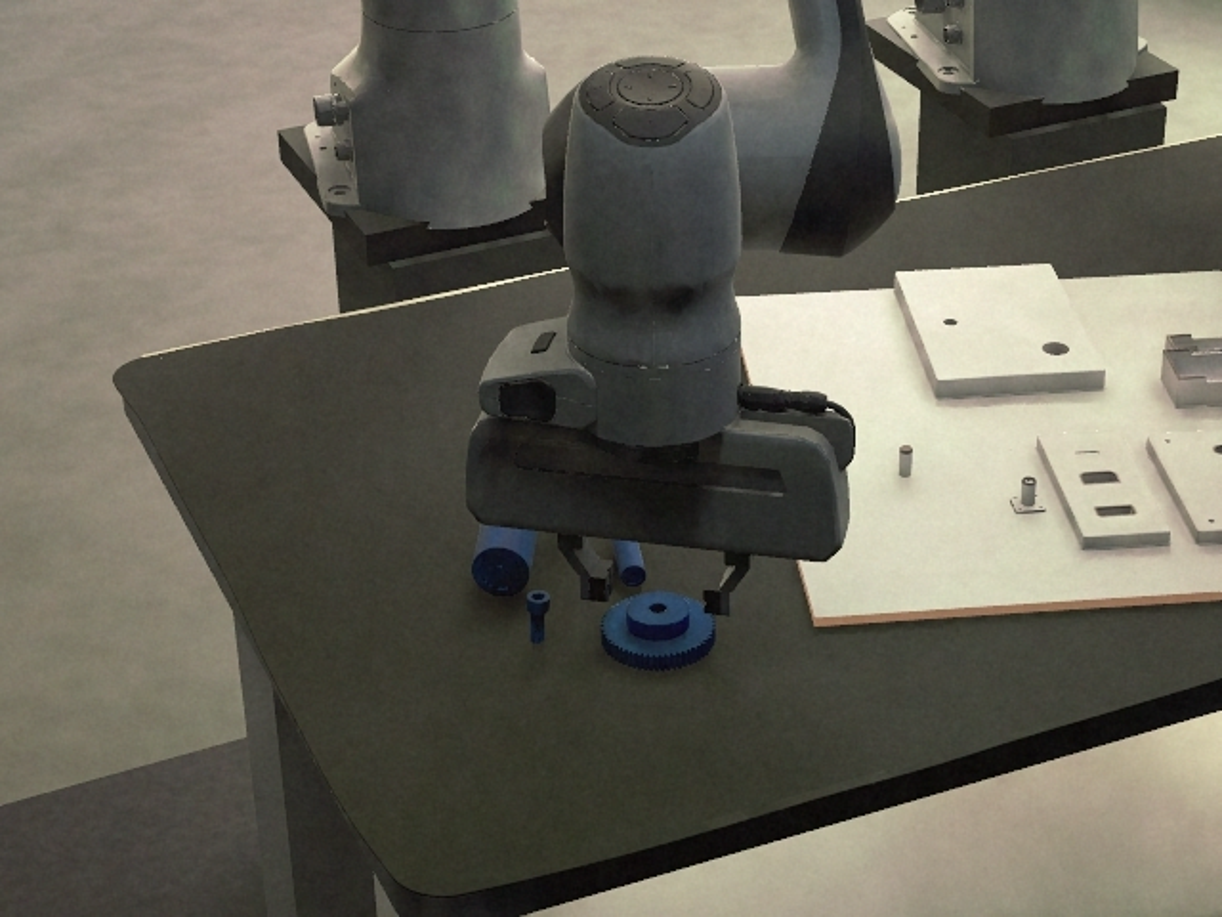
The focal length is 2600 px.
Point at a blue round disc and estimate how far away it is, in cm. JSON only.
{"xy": [663, 633], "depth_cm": 138.5}
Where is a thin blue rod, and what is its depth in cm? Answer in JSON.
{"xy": [632, 553], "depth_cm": 145.4}
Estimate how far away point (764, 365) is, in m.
1.657
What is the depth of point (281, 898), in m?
1.582
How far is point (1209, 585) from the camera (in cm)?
143.0
